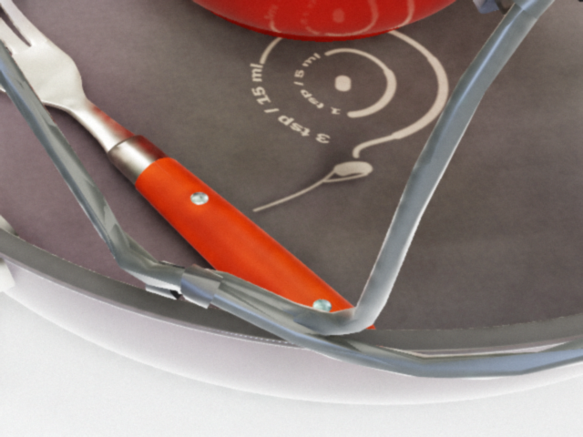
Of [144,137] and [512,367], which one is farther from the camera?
[144,137]

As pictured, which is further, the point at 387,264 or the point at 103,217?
the point at 103,217

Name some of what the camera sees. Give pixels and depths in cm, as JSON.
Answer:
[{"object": "red-handled utensil", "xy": [166, 183], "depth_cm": 48.2}]

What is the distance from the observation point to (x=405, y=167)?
20.02 inches

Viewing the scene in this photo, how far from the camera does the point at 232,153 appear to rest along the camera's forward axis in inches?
19.99

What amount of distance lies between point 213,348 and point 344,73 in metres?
0.156

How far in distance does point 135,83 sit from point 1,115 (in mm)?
41

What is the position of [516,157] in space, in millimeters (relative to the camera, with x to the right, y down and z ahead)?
(66, -18, 515)

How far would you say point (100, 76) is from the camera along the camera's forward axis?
0.528 m

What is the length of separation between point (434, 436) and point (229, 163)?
10.7cm

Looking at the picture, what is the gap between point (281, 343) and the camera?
384 millimetres

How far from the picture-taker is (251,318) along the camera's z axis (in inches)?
14.44

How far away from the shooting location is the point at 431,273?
18.84 inches

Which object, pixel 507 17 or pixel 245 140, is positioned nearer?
pixel 507 17

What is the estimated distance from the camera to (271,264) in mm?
461

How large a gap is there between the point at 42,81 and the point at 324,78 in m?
0.084

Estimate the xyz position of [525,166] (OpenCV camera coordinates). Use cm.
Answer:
(6.8, -1.5, 51.2)

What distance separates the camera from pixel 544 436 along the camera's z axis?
44.6 centimetres
